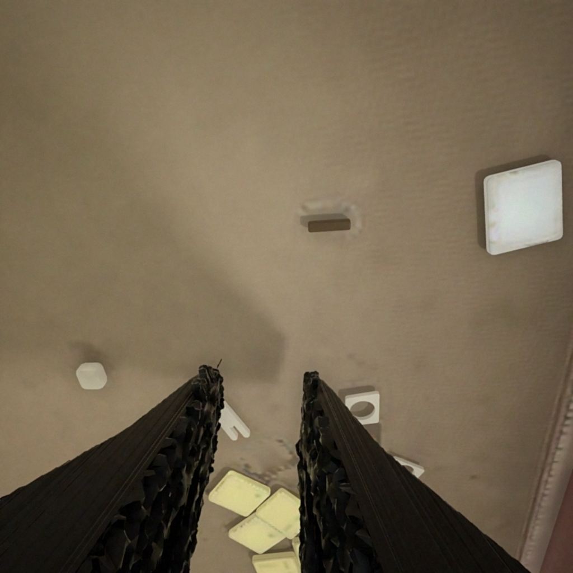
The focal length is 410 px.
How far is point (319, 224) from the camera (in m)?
0.085
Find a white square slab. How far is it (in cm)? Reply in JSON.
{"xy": [510, 193], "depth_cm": 8.1}
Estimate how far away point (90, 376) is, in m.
0.102
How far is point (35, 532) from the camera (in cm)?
3.7
